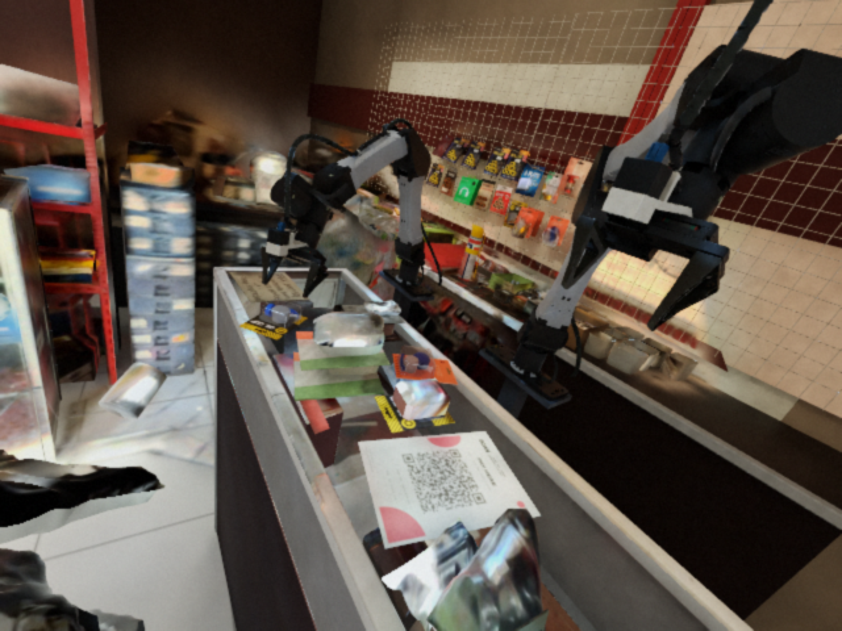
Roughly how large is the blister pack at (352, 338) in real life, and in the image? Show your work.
Real span: about 15.3 cm
Edges: (297, 343), (384, 336)
Span in pixels = sqrt((384 - 297)^2 + (343 - 336)^2) = 87 px
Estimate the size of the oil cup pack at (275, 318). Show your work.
Real span: about 10.5 cm
Edges: (256, 332), (296, 304)
Span in pixels = sqrt((296 - 256)^2 + (332 - 304)^2) = 49 px
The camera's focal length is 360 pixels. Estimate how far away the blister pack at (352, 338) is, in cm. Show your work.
Depth = focal length * real span / span in pixels = 360 * 15.3 / 87 = 63.3 cm
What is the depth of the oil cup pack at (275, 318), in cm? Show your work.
Depth = focal length * real span / span in pixels = 360 * 10.5 / 49 = 77.1 cm
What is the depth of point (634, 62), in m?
1.279
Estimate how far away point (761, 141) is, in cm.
27.9
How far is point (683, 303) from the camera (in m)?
0.342
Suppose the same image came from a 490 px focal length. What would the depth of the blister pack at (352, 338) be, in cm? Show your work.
Depth = focal length * real span / span in pixels = 490 * 15.3 / 87 = 86.2 cm
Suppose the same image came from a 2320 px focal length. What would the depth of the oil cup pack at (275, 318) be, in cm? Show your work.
Depth = focal length * real span / span in pixels = 2320 * 10.5 / 49 = 497.1 cm
